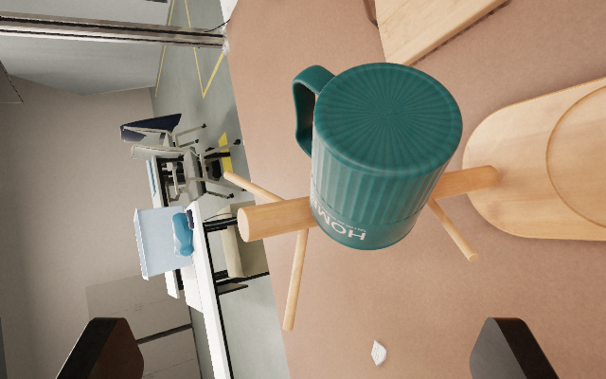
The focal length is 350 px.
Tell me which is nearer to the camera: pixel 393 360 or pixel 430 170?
pixel 430 170

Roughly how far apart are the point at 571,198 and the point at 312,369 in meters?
0.730

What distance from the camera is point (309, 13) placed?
665mm

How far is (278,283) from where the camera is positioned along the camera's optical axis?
38.58 inches

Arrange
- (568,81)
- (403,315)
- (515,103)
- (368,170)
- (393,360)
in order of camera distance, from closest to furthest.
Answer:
1. (368,170)
2. (568,81)
3. (515,103)
4. (403,315)
5. (393,360)

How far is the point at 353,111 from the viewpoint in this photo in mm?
183

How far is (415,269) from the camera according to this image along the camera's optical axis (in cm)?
51.4

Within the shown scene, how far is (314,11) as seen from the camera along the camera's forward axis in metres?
0.647

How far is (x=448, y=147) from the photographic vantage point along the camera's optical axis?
0.557 feet

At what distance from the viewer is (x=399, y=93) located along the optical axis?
0.619 feet

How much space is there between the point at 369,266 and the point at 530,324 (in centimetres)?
26.5

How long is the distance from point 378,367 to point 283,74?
0.619 m

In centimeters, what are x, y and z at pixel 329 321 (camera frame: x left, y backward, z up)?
(-5.8, -75.6, -28.3)

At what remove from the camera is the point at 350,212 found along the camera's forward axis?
205mm

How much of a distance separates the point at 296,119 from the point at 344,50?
1.296 ft

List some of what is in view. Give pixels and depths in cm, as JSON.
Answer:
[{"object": "paper slip", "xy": [379, 354], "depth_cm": 61.1}, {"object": "teal cup", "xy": [379, 137], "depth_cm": 17.5}]

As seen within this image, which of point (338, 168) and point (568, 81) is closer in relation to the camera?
point (338, 168)

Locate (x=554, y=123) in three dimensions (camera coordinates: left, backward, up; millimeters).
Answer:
(-226, -318, 59)
